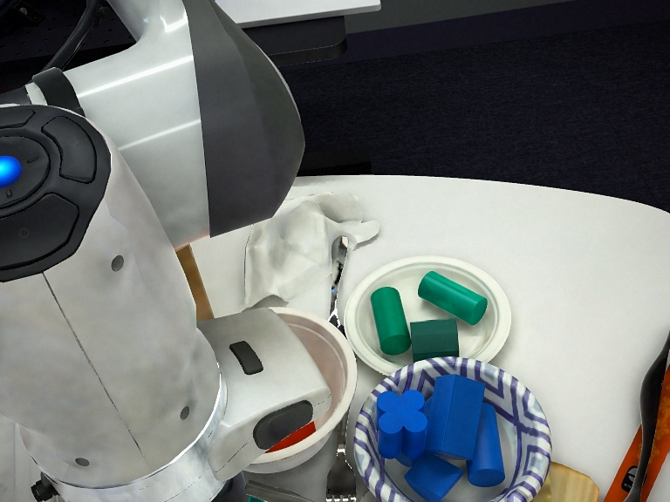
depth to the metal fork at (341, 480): 62.8 cm.
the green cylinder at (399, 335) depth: 69.6 cm.
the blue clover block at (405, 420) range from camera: 58.4 cm.
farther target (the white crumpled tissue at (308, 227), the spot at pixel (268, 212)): The white crumpled tissue at (308, 227).
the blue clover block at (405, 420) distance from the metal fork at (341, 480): 8.6 cm.
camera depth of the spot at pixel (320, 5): 89.0 cm.
